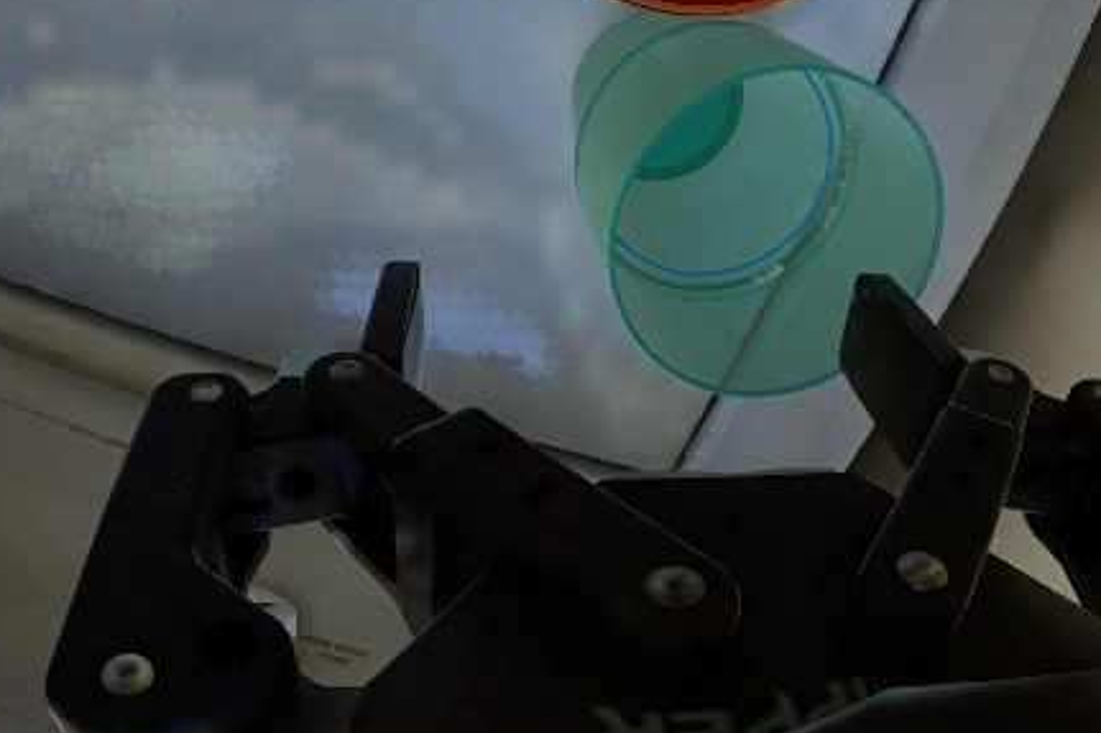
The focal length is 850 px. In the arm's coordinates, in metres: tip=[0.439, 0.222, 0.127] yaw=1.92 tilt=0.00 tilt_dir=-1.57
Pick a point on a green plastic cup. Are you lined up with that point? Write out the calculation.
Green plastic cup: at (757, 187)
Spot straight below the gripper: (572, 103)
Offset right in the picture: about 0.064 m
Offset up in the picture: about -0.018 m
Picture right, in the arm's axes = (cos(yaw), sin(yaw)) = (cos(1.92), sin(1.92)) = (-0.342, 0.940)
Picture up, in the arm's axes = (-sin(yaw), cos(yaw)) = (-0.940, -0.342)
Move = offset right * picture right + offset up * picture up = 0.064 * (-0.342, 0.940) + (-0.018) * (-0.940, -0.342) = (-0.005, 0.066) m
Target = tip + move = (0.439, 0.222) + (-0.005, 0.066) = (0.434, 0.288) m
Distance to move = sqrt((-0.005)^2 + 0.066^2) = 0.066 m
Lined up (within 0.02 m)? 0.066 >= 0.02, so no
